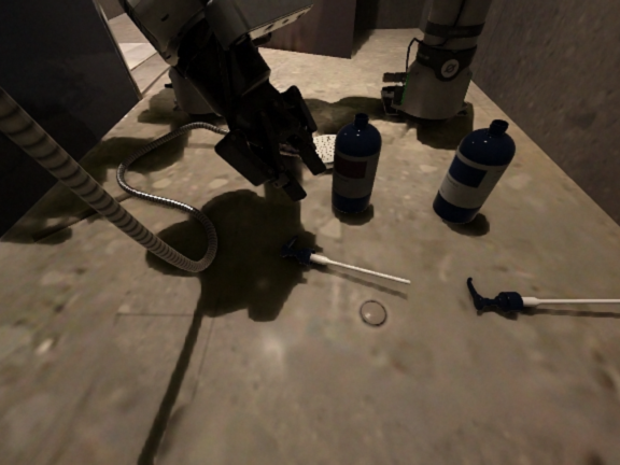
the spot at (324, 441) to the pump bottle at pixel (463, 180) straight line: 384 mm.
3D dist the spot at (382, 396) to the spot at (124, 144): 759 mm.
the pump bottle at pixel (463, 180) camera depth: 400 mm.
